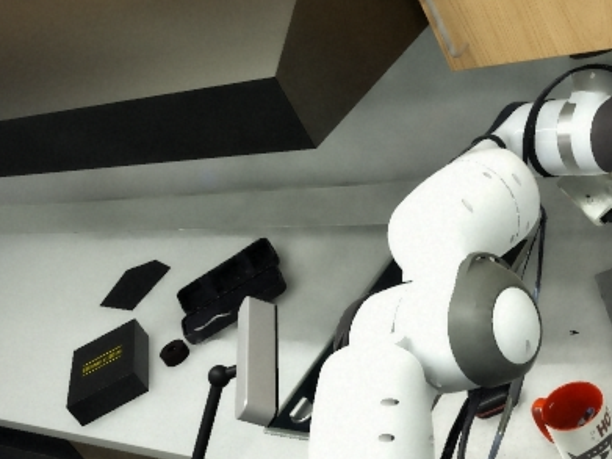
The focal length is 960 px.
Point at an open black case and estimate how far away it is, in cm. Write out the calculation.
Location: (202, 306)
Endpoints: (181, 319), (279, 260)
Apparent size = √((279 − 181)² + (319 − 260)²) = 114 px
Real size ≈ 23.3 cm
Distance = focal length × real size ÷ apparent size = 960 × 23.3 ÷ 114 = 196.2 cm
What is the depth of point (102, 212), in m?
2.550
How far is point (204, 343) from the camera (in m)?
1.926
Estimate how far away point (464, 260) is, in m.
0.896
